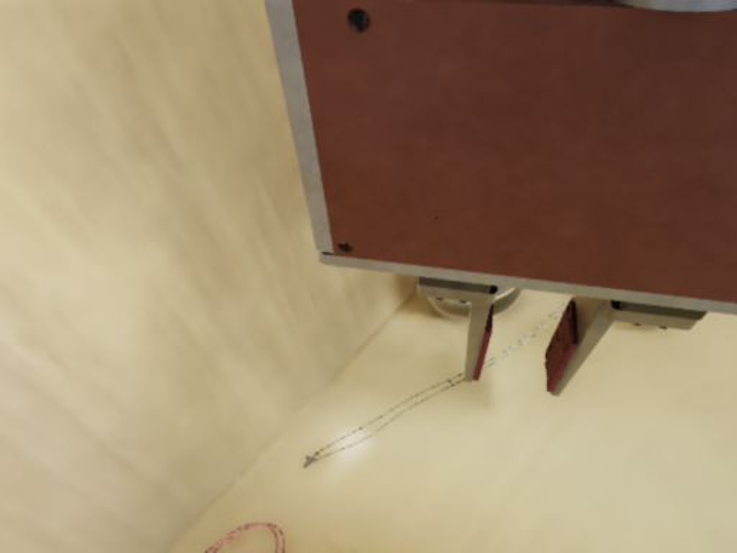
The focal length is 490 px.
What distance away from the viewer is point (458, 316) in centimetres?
29.8

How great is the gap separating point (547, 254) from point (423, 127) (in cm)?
5.2

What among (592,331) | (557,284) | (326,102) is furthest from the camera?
(592,331)

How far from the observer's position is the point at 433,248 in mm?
143

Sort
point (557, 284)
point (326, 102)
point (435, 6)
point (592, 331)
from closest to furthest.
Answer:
point (435, 6), point (326, 102), point (557, 284), point (592, 331)

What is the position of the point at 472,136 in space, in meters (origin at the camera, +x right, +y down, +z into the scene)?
(0.024, -0.032, 0.111)

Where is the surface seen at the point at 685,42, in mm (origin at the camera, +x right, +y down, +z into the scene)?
(56, -42, 87)

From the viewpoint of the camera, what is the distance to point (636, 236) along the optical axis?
4.90 inches

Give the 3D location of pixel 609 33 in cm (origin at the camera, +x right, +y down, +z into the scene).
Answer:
(4.4, -4.4, 8.9)

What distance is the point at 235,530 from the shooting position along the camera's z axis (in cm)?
23.7

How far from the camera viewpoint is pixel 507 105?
4.07 inches

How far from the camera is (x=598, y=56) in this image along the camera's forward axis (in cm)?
9.2

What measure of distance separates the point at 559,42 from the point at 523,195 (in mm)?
38

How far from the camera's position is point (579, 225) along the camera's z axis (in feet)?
0.411

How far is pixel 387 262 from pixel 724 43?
9.4 centimetres

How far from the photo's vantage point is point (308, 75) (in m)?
0.107

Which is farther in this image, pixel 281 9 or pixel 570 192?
pixel 570 192

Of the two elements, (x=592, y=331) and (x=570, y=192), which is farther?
(x=592, y=331)

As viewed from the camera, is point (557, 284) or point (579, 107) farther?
point (557, 284)

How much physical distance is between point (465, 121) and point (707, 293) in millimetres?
86

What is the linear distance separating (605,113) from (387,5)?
49mm

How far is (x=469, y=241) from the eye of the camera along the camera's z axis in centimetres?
13.8

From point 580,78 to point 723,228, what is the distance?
0.055 m
